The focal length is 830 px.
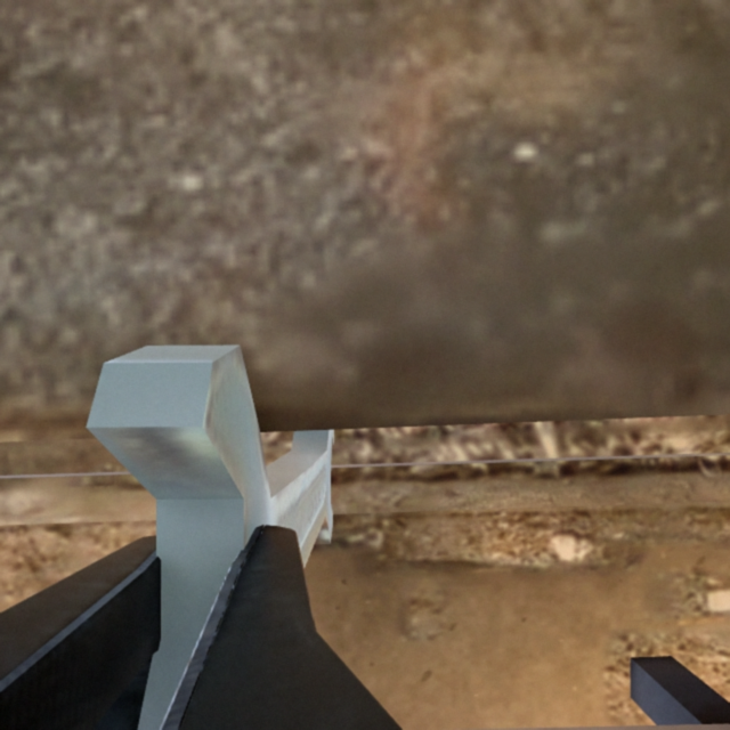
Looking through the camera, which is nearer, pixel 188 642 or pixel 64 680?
pixel 64 680

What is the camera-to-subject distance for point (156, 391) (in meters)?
0.07

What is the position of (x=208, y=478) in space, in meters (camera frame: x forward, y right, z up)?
(0.080, -0.015, -0.011)

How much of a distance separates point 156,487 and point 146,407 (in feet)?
0.06

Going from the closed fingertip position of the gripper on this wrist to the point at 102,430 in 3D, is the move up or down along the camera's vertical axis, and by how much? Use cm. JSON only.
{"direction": "up", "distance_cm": 2.0}

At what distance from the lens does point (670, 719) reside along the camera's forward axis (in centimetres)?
74.7

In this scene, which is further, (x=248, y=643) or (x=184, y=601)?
(x=184, y=601)

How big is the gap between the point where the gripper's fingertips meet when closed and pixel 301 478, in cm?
6.1

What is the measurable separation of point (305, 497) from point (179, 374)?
0.11 m

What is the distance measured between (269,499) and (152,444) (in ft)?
0.14

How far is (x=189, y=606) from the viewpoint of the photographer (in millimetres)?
87

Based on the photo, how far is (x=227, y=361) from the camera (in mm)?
77

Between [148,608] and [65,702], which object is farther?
[148,608]

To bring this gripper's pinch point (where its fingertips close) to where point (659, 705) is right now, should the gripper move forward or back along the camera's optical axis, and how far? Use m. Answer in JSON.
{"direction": "forward", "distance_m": 0.670}

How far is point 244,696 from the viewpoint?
2.05 inches

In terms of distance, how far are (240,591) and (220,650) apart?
15 millimetres

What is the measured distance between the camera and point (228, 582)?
3.02 inches

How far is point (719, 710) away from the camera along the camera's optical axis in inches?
27.75

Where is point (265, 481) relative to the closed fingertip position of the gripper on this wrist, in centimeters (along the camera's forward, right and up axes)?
(0.4, 0.5, 1.0)

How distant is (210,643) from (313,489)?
0.14 m

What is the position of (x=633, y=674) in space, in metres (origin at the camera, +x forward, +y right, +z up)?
(0.842, 0.271, -0.313)

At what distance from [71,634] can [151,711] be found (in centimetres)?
2.2

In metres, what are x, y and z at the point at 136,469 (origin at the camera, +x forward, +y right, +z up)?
(0.077, -0.021, -0.010)

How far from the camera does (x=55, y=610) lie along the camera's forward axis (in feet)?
0.23

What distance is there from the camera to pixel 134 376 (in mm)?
69
